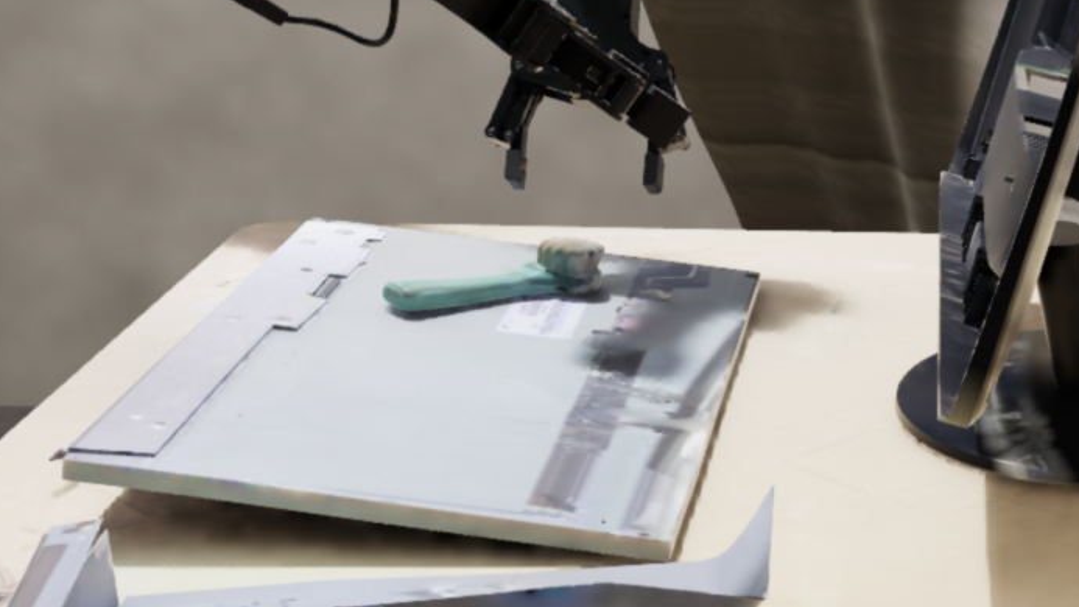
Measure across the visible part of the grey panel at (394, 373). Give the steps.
Real span ≈ 26.7 cm
Edges: (176, 344), (715, 417)
Span in the image = √((715 − 176)² + (417 − 344)²) = 544 px
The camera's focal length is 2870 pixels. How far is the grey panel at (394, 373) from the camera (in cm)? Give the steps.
Depth = focal length × real span ÷ span in the image = 2870 × 26.7 ÷ 544 = 140.9 cm
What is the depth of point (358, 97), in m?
3.473
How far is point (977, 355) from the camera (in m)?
1.173
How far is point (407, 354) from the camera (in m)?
1.438
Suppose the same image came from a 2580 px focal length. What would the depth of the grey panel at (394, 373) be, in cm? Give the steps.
Depth = focal length × real span ÷ span in the image = 2580 × 26.7 ÷ 544 = 126.6 cm
